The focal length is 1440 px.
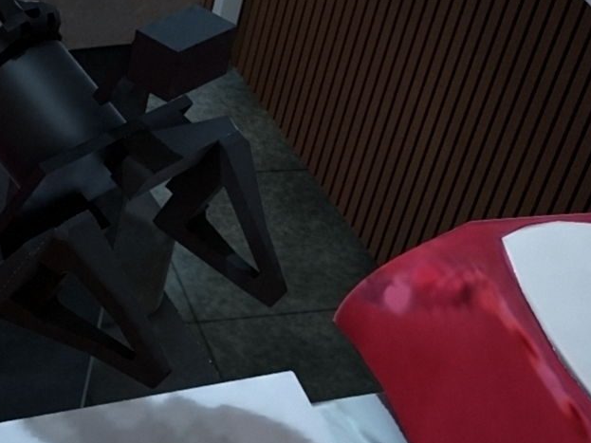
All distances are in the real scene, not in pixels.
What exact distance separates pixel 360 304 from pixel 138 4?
43.5cm

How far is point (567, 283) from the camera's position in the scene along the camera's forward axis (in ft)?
2.590

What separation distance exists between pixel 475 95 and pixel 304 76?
1.573 feet

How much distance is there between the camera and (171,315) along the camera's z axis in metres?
1.720

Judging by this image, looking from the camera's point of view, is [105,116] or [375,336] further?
[375,336]

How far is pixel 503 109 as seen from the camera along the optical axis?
6.349ft

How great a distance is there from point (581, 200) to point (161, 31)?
51.26 inches

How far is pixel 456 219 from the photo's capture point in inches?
81.24

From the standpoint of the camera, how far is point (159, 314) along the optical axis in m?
1.716

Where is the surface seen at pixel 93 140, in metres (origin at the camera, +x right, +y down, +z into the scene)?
(-0.088, -0.035, 0.627)

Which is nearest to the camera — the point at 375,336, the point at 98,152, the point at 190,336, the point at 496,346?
the point at 98,152

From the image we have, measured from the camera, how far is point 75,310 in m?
1.403

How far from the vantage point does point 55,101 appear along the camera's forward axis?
63.8cm

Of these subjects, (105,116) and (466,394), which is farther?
(466,394)

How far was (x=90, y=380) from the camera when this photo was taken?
5.277ft

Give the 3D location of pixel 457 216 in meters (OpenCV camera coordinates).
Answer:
(0.232, -0.007, 2.061)

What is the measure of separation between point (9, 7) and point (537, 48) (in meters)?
1.305
